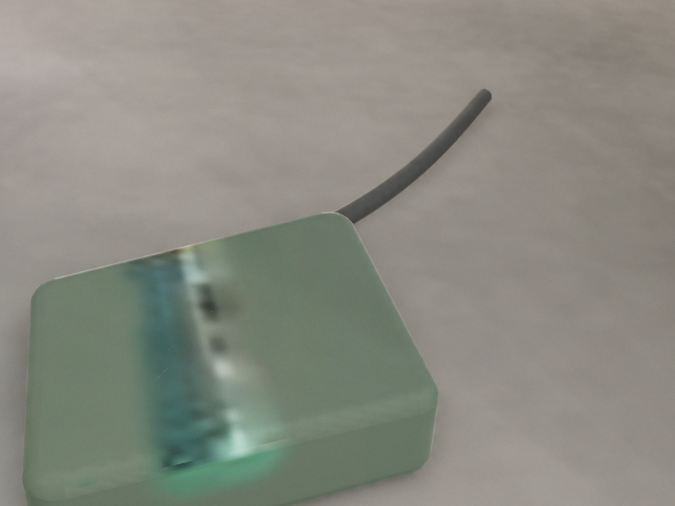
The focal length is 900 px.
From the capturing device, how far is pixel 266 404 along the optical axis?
0.16 meters

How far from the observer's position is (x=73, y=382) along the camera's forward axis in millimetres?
163

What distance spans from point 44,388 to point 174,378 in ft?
0.07

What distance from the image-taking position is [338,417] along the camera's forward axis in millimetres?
159

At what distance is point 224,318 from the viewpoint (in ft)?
0.60

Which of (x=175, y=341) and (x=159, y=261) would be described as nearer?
(x=175, y=341)

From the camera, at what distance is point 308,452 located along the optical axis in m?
0.16

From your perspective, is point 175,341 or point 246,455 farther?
point 175,341

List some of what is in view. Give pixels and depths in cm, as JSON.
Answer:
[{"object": "green box", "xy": [201, 381], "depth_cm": 16.5}]

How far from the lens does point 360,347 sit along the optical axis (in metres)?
0.18

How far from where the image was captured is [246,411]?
6.25 inches

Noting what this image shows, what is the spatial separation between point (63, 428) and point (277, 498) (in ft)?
0.13

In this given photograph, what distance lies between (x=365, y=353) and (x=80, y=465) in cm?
5.6

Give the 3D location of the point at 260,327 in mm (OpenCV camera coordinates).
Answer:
(-15, 15, 180)

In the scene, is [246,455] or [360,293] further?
[360,293]

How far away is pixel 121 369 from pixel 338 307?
0.151ft

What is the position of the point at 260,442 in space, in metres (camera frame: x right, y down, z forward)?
(-0.013, 0.032, 0.154)

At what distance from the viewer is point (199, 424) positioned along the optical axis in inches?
6.11
